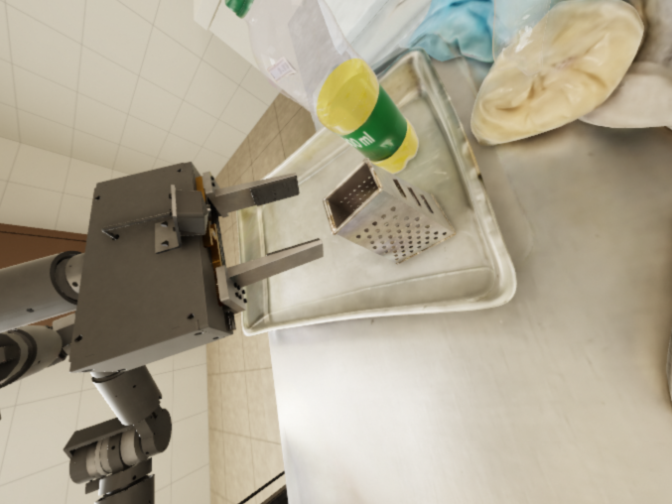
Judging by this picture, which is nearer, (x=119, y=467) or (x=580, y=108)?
(x=580, y=108)

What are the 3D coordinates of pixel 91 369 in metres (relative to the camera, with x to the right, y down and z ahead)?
(-0.153, 0.074, 0.133)

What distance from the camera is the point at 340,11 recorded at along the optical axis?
48.1 cm

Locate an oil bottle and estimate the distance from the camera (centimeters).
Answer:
[329,69], 19.4 centimeters

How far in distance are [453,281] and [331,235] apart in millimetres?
214

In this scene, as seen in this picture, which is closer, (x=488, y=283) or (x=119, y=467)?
(x=488, y=283)

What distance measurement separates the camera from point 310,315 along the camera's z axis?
0.43 metres

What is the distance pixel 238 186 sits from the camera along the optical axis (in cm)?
20.3

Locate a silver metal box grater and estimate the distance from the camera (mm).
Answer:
(380, 200), 196 mm

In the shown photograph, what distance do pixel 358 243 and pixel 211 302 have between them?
15.2 cm

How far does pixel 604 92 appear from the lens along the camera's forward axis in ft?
0.67

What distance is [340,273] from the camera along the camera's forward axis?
0.40 meters

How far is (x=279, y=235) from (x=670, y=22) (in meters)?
0.52

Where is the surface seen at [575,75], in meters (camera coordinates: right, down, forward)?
(0.199, -0.148, 0.204)

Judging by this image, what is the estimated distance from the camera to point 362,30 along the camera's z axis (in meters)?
0.46

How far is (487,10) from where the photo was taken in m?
0.26

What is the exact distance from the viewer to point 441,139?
1.042ft

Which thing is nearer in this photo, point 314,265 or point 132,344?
point 132,344

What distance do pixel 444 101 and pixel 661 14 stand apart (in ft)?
0.46
